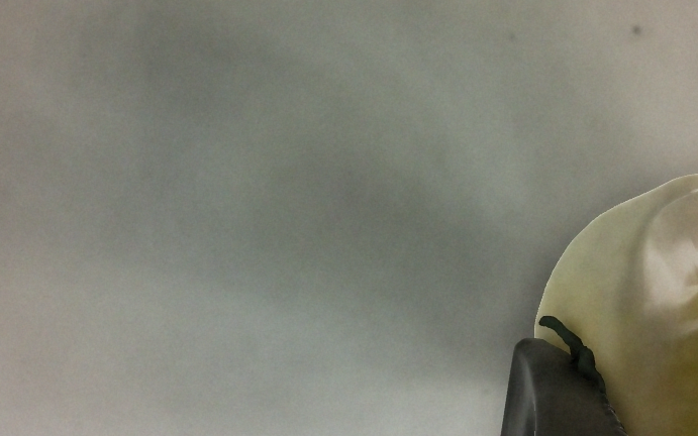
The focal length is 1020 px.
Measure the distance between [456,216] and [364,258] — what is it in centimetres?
1.3

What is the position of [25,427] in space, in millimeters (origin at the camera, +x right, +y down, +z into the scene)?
(-43, 28, 136)

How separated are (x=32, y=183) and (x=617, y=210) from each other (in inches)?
2.88

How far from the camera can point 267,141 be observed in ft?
0.429

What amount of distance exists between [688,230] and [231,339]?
0.063 meters

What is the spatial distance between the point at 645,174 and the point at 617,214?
1.41 inches

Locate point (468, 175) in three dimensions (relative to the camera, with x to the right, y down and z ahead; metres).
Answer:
(0.016, -0.006, 0.133)

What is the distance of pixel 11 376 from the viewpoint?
13.5 cm

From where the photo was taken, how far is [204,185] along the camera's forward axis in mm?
131

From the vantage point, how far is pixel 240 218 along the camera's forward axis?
0.133 m

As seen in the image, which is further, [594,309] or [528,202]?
[528,202]

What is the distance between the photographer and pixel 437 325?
0.137 metres

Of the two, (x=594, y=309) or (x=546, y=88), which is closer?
(x=594, y=309)

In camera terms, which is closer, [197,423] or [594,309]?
[594,309]

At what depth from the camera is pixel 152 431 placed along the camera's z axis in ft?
0.452

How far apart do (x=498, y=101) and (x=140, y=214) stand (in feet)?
0.159

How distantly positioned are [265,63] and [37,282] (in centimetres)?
4.1

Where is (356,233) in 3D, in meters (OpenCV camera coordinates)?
(0.001, 0.002, 0.134)

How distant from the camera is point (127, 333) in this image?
135mm

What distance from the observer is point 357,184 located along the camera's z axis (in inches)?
5.22

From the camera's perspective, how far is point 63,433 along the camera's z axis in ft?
0.449
